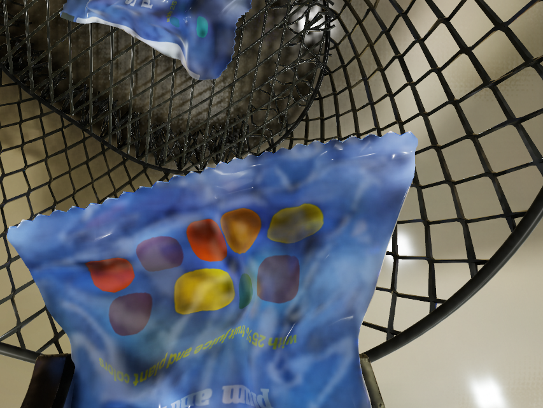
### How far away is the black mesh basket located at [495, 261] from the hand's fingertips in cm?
7.2 cm

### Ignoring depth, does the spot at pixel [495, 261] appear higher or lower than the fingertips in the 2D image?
higher

